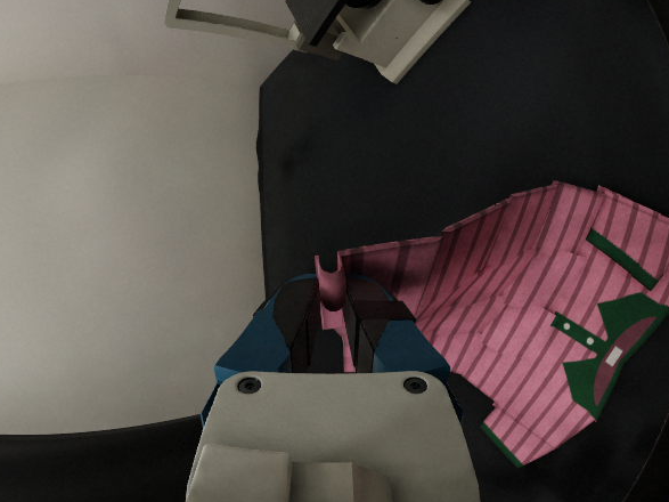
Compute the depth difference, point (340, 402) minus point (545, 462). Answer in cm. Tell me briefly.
About -20.2 centimeters.

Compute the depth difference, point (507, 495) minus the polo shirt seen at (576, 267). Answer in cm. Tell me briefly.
About 5.9 centimeters.

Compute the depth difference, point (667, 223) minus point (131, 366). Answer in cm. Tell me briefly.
About -58.0 centimeters.

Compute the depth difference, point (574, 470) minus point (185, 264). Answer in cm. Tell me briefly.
About -62.3 centimeters.

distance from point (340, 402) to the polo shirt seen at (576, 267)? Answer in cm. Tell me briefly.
Somewhere around 31.9 centimeters.

